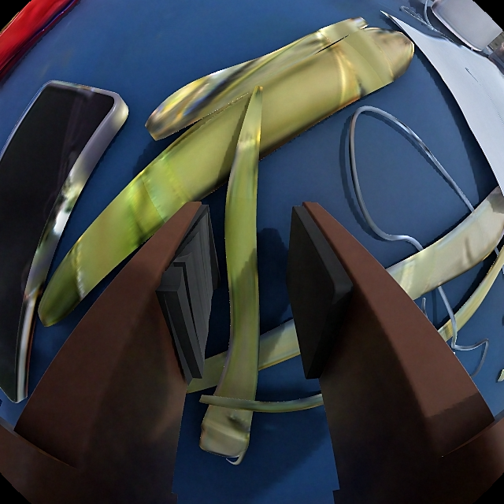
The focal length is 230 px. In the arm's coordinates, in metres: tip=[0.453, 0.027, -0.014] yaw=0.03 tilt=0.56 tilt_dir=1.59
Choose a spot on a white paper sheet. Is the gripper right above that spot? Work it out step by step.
White paper sheet: at (479, 129)
Spot straight below the gripper: (251, 248)
Offset right in the image: about 0.140 m
Offset up in the image: about 0.074 m
Image right, in the arm's axes = (cos(yaw), sin(yaw)) = (cos(0.03), sin(0.03)) = (1.000, 0.030)
Image up, in the arm's axes = (-sin(yaw), cos(yaw)) = (-0.030, 1.000)
Move = offset right * image right + offset up * image up = 0.140 * (1.000, 0.030) + 0.074 * (-0.030, 1.000) = (0.138, 0.078) m
Goal = tip + move = (0.453, 0.027) + (0.138, 0.078) = (0.591, 0.105) m
Distance to move = sqrt(0.138^2 + 0.078^2) = 0.159 m
Lined up (within 0.02 m)? 0.159 >= 0.02, so no
